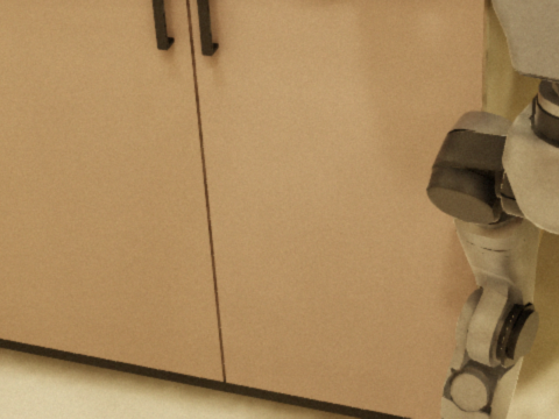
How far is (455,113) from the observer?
1920mm

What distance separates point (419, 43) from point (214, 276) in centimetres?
51.3

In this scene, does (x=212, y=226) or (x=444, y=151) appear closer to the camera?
(x=444, y=151)

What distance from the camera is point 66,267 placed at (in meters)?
2.293

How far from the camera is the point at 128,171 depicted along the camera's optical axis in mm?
2148

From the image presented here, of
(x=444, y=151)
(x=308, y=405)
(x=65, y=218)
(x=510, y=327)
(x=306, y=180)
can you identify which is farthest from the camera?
(x=308, y=405)

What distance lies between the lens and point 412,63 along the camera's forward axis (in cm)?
189.9

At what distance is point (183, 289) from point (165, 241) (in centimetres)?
8.3

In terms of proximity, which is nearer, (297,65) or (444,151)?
(444,151)

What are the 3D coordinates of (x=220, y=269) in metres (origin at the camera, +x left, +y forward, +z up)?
(0.082, 2.196, -0.083)

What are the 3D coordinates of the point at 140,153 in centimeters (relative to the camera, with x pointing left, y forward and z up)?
(18.7, 212.2, 7.6)

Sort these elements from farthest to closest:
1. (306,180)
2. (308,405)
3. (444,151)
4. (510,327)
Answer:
(308,405) → (306,180) → (510,327) → (444,151)

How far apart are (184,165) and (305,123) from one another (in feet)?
0.651

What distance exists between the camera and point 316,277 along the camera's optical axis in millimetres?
2146

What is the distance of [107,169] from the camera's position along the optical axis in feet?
7.081

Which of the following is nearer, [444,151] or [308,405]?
[444,151]

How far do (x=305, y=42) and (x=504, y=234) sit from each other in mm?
349

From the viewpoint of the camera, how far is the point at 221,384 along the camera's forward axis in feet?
7.971

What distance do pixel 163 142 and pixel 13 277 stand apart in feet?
1.287

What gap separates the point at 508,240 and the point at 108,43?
58.7 cm

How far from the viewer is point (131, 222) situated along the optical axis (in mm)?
2201

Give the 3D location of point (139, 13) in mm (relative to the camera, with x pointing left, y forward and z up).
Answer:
(177, 1990, 247)

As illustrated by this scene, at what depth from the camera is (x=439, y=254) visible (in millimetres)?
2053
